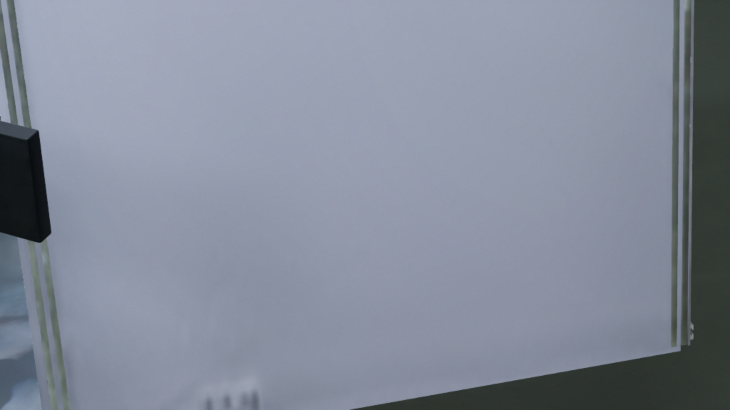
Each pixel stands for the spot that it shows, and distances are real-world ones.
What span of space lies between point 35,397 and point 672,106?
44.97 inches

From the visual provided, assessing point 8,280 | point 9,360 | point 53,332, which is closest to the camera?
point 53,332

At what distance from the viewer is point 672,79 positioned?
367.3 centimetres

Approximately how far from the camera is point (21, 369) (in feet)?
12.68

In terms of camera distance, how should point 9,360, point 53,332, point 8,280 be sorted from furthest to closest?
point 8,280
point 9,360
point 53,332

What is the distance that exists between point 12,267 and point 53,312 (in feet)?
2.04

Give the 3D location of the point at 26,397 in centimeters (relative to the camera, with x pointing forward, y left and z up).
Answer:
(378.2, 55.7, -31.7)

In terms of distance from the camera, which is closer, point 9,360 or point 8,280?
point 9,360

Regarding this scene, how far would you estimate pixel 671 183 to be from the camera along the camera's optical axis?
3.76 meters

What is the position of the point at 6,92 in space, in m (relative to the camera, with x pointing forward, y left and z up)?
(3.406, 0.530, 0.167)

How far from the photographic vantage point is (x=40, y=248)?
139.03 inches

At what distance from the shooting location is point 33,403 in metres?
3.77

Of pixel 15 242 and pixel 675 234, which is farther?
pixel 15 242

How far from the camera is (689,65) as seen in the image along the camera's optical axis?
3667mm

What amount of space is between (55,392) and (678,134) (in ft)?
3.55

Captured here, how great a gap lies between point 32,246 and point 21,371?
1.316 feet

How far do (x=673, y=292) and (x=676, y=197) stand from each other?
0.18 metres

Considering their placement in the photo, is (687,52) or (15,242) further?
(15,242)

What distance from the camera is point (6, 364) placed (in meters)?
3.88

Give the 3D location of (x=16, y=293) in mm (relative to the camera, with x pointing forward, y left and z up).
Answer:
(4097, 620, -158)

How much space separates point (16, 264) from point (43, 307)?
0.64 meters

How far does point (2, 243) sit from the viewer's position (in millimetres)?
4272

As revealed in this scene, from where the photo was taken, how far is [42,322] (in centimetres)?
358.7
